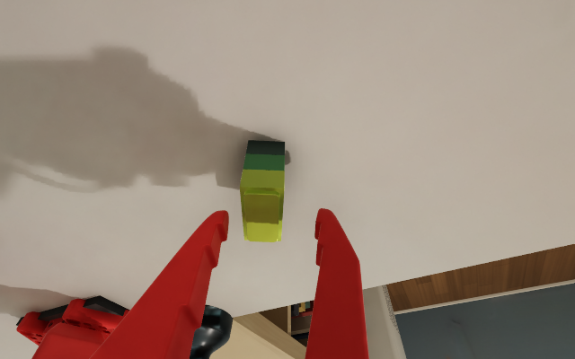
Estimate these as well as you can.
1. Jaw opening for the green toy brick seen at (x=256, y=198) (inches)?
0.6 in
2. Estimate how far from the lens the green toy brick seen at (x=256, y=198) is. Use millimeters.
99 mm
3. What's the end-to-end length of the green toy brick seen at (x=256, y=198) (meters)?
0.042 m
